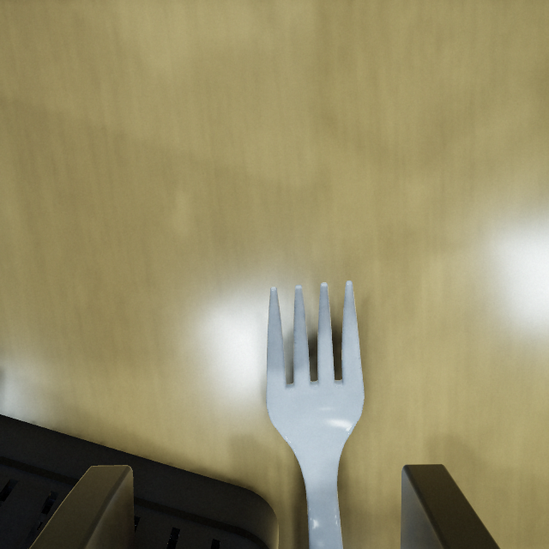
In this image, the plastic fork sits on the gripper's right.
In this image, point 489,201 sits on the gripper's right.
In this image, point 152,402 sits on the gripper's left.
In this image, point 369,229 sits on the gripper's right.
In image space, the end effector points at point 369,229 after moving up.
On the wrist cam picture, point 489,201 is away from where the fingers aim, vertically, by 2 in up.
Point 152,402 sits 7 in from the camera.
